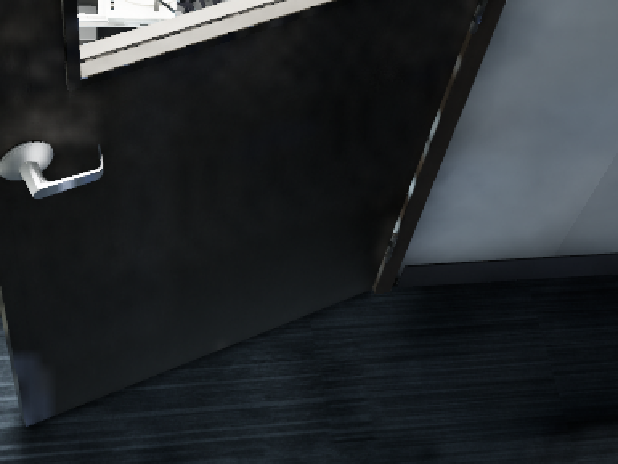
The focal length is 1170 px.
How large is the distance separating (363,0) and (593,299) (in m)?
1.40

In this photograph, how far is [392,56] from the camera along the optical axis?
2.08m

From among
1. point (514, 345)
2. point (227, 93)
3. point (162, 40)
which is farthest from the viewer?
point (514, 345)

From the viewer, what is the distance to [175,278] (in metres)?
2.38

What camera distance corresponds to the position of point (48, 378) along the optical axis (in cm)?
247.0

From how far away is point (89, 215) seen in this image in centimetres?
202.4

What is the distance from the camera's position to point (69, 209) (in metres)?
1.98

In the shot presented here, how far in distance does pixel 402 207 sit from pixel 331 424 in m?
0.54

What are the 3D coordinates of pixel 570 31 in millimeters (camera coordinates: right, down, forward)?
(483, -371, 2195)

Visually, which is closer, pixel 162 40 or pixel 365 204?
pixel 162 40

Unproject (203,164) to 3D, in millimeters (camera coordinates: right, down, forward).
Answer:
(-188, -119, 2067)

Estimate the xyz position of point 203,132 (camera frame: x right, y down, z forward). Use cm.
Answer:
(-18.0, -16.9, 198.3)

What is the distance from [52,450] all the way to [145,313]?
432 mm

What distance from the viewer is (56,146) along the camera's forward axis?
5.955 feet

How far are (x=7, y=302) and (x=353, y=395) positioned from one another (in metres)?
0.97

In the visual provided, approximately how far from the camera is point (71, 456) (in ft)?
8.55

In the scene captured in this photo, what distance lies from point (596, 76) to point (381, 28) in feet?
1.83

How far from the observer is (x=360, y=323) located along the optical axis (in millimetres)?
2890

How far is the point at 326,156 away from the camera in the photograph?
7.420 ft

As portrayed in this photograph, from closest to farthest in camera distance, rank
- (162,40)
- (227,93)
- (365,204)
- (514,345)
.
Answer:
(162,40)
(227,93)
(365,204)
(514,345)

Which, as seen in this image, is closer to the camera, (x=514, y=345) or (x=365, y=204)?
(x=365, y=204)

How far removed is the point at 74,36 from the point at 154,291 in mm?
860
